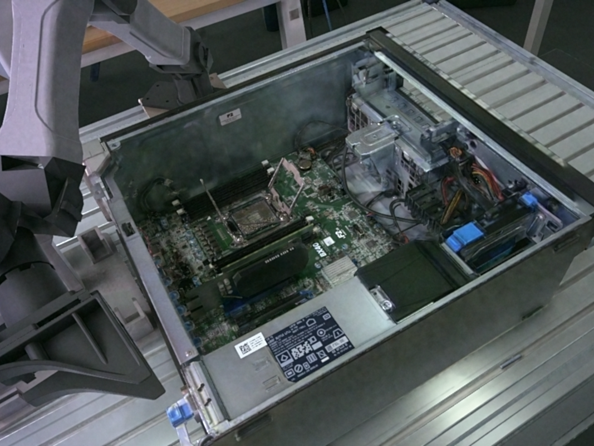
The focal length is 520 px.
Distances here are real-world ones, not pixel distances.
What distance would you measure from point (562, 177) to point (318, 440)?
1.235 ft

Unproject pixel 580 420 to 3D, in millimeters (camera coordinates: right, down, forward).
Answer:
(644, 449, 1168)

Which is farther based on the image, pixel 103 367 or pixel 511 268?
pixel 511 268

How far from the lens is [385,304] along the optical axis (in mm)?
477

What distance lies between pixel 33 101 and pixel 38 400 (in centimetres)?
27.6

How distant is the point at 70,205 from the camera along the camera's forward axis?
1.687ft

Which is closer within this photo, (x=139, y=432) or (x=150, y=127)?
(x=139, y=432)

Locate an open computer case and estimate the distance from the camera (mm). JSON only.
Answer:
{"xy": [225, 268], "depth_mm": 668}

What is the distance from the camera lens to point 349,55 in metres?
0.767

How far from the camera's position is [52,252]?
2.112 feet

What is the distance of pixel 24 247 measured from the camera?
48.9 centimetres

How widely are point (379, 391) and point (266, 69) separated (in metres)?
0.699

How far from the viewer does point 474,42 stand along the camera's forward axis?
1.026 metres

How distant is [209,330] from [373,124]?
35.9cm

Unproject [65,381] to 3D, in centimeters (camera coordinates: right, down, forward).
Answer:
(-20.7, 14.1, 47.7)

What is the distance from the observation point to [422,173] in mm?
676

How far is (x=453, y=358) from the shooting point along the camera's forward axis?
58.6cm

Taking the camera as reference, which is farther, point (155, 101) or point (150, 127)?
point (155, 101)
